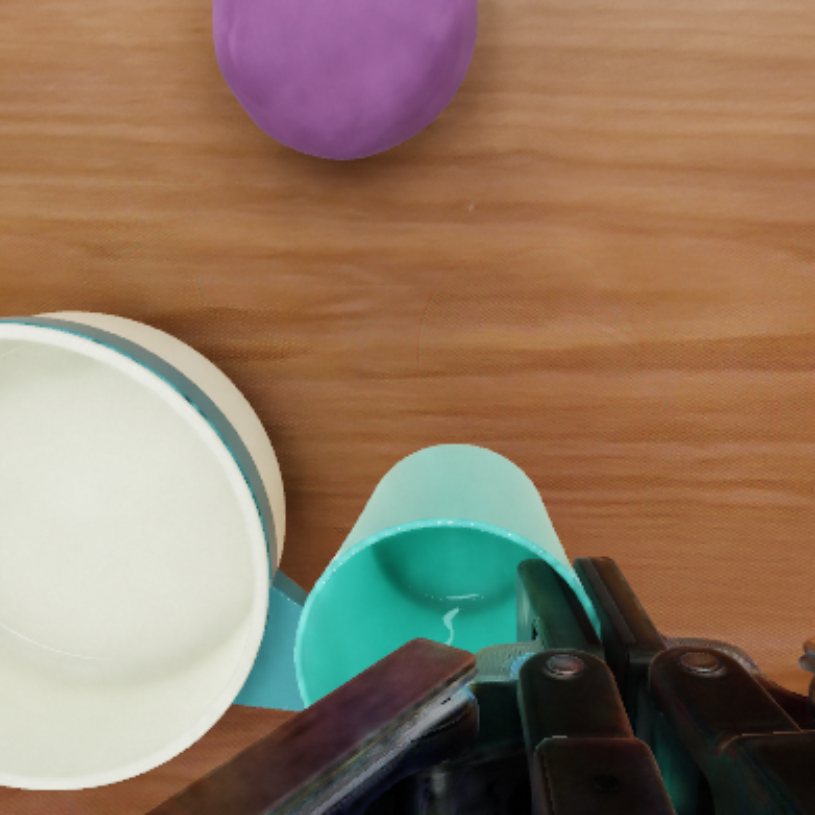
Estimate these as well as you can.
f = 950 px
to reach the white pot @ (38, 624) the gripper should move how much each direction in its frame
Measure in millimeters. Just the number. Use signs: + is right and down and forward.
-140, 64, 124
